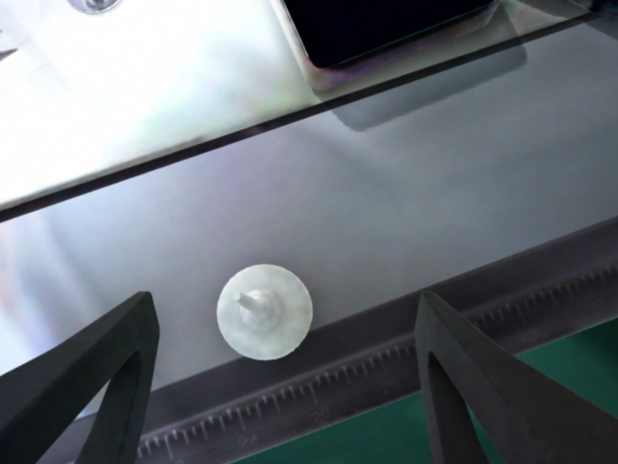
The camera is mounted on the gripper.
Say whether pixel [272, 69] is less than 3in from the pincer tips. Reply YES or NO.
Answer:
NO.
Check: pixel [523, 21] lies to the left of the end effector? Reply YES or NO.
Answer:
NO.
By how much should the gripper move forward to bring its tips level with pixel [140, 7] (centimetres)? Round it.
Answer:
12cm.
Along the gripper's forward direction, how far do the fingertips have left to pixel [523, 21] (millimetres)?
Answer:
112mm.
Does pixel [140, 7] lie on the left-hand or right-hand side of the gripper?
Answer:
Left.
